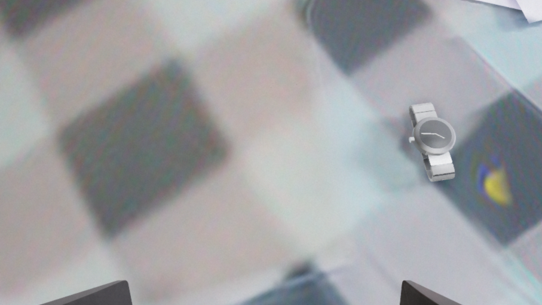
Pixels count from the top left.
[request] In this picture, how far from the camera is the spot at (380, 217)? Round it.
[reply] I'd say 26 cm.
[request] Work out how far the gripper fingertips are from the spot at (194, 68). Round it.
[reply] I'd put it at 24 cm.
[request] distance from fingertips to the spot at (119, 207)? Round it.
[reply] Around 19 cm, I'd say.
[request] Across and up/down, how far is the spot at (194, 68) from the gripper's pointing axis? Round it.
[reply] Aligning the claw with the spot at (194, 68) in gripper coordinates takes 8 cm left and 7 cm up.
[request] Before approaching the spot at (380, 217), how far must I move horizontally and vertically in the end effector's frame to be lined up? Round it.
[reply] It's 7 cm right and 3 cm down in the gripper's frame.
